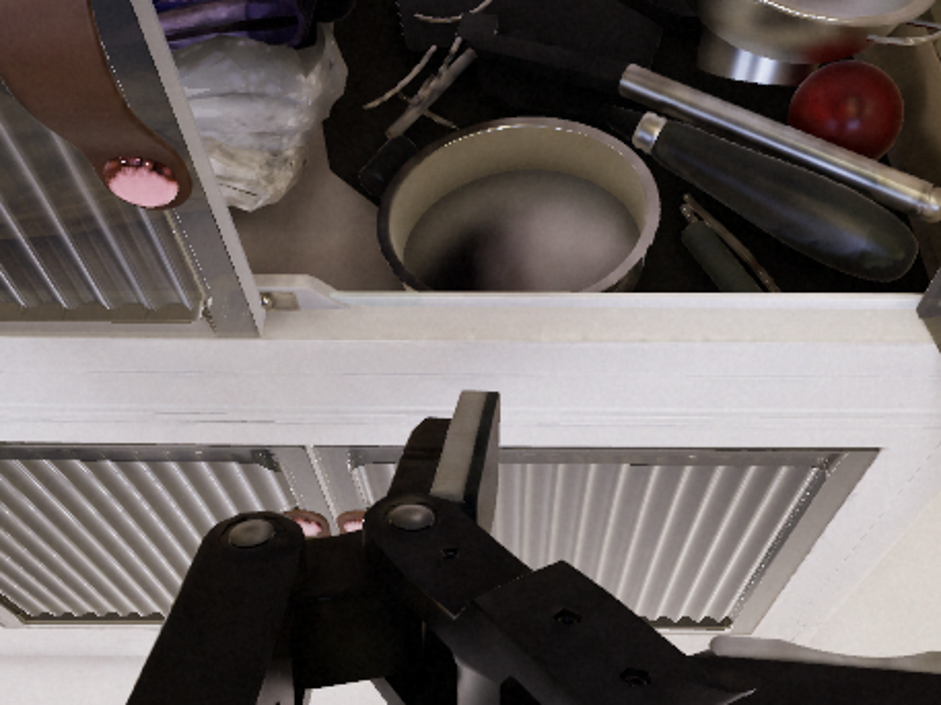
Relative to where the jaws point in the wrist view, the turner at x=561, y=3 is 6.9 centimeters up.
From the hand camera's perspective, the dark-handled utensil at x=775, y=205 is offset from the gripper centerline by 0.9 centimeters up.
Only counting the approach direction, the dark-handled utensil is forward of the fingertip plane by 14.3 centimeters.
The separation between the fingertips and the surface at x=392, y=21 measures 28.9 centimeters.
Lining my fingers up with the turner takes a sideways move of 3.4 centimeters to the left.
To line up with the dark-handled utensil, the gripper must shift right.
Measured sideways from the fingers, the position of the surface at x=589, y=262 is 2.2 centimeters to the left.
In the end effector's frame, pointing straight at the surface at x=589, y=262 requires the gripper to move down.
